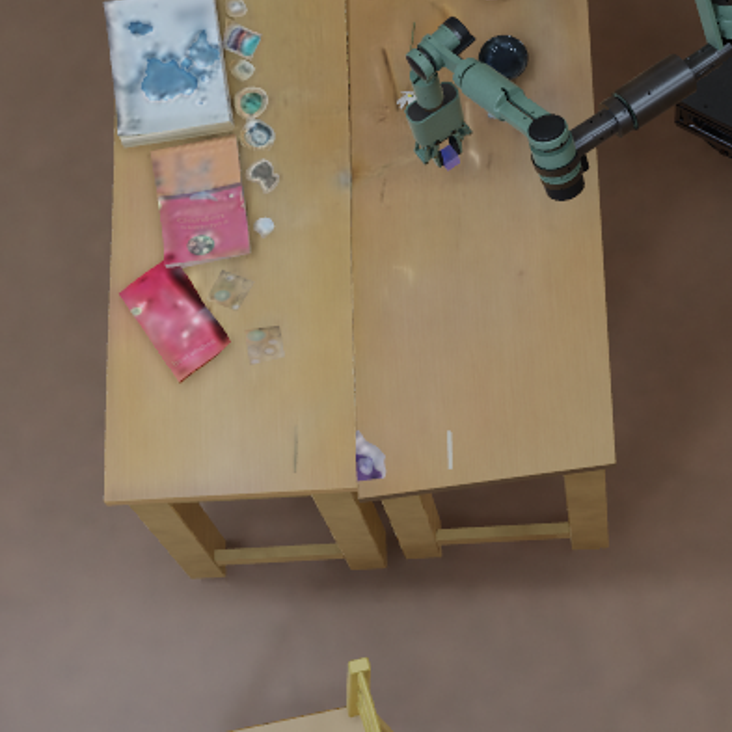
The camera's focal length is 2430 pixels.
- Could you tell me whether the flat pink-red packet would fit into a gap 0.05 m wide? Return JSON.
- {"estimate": false}
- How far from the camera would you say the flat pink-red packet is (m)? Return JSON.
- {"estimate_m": 4.38}
